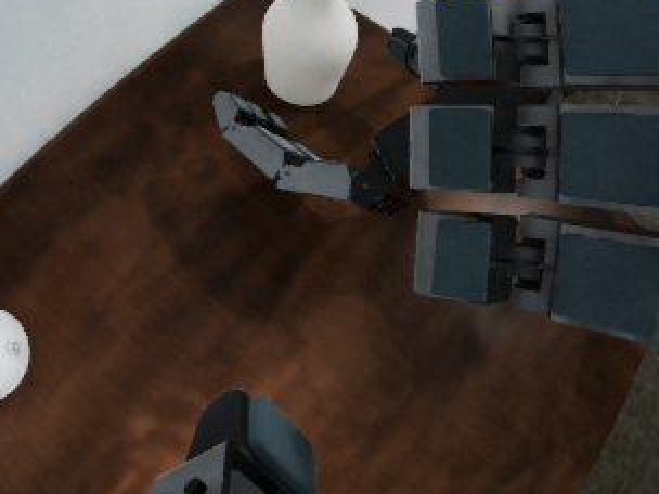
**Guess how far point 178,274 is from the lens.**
437 millimetres.

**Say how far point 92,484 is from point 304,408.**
181 millimetres.

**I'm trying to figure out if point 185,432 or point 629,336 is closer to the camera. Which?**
Point 629,336.

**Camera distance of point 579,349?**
484 millimetres.

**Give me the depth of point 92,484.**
357 millimetres.

